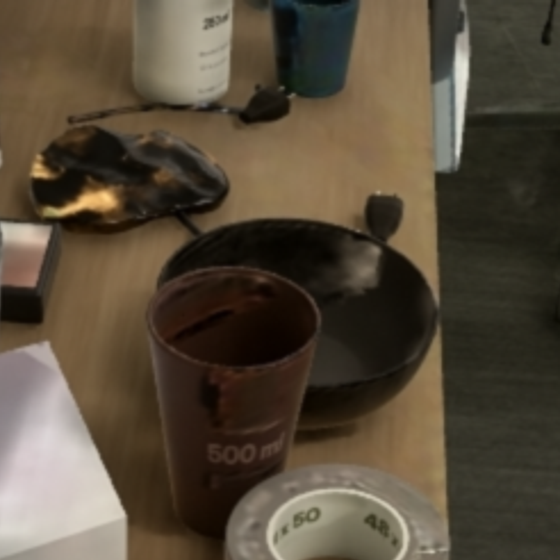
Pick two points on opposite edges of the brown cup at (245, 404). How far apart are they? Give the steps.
Physical span ≈ 11.9 cm
Endpoints: (225, 266), (258, 484)
Apparent span = √((258 - 225)² + (484 - 266)²) = 220 px
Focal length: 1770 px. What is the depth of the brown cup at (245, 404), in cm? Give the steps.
Depth = focal length × physical span / apparent span = 1770 × 11.9 / 220 = 95.7 cm
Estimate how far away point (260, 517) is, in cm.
93.3
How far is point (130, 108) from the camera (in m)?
1.34
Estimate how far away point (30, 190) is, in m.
1.22
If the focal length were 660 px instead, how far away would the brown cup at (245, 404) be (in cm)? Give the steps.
Depth = focal length × physical span / apparent span = 660 × 11.9 / 220 = 35.7 cm
